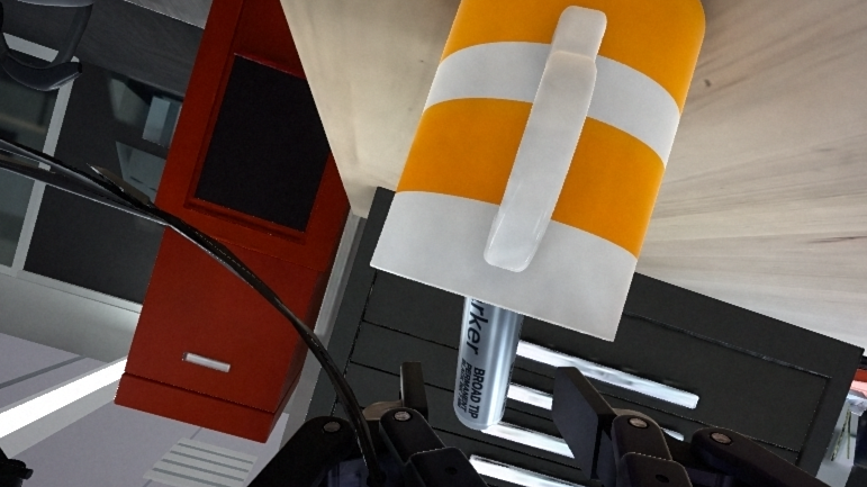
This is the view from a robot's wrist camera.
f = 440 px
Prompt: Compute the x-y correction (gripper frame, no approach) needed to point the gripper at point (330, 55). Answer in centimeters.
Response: left by 6.5 / up by 12.9

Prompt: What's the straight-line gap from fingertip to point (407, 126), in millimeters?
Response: 170

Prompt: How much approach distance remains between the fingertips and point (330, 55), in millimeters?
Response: 70

